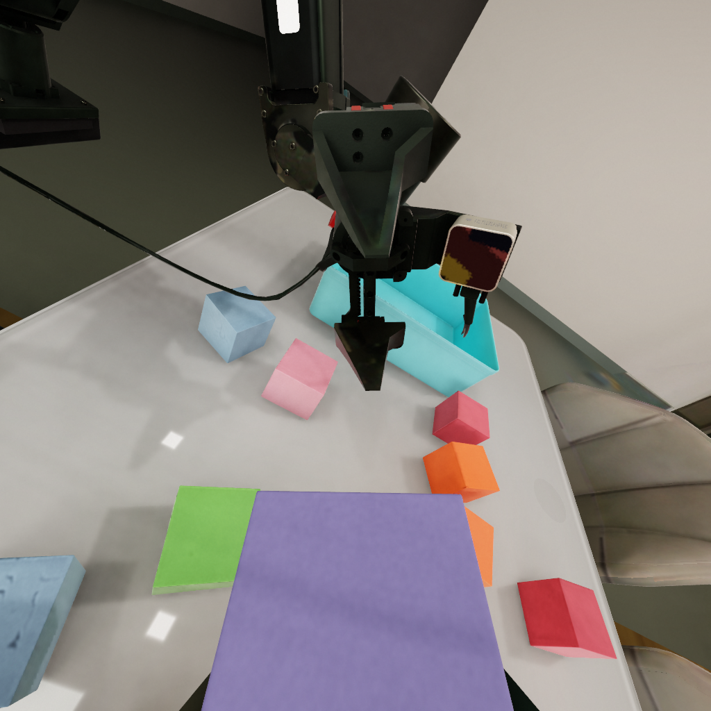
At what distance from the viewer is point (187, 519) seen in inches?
8.18

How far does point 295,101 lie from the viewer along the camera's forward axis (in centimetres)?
24.0

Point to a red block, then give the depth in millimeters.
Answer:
(573,630), 303 millimeters

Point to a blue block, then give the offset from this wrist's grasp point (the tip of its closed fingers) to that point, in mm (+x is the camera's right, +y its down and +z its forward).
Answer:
[221,325], offset (-155, -113, 246)

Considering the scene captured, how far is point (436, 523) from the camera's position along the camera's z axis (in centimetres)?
7.8

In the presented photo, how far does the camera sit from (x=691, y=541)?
0.52 metres

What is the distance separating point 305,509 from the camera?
8.1 cm

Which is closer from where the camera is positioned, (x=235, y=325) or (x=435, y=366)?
(x=235, y=325)

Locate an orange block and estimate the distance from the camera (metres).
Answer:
(475, 474), 0.368 metres

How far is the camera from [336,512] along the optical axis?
3.15 inches

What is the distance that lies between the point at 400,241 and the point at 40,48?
462 millimetres

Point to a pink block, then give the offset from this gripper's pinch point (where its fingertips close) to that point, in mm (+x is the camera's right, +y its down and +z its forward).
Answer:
(307, 379), offset (-55, -52, 239)

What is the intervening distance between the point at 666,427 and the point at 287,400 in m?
0.85

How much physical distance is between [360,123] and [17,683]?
0.32 meters

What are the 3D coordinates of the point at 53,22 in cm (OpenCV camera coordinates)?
(-33.2, -36.5, 32.3)

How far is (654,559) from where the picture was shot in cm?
48.3

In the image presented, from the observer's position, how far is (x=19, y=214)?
3.886ft

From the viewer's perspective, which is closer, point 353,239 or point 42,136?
point 353,239

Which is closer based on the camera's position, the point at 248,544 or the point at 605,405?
the point at 248,544

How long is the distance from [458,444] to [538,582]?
7.02 inches

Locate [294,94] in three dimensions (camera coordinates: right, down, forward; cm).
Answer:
(-5.0, -21.1, 23.8)
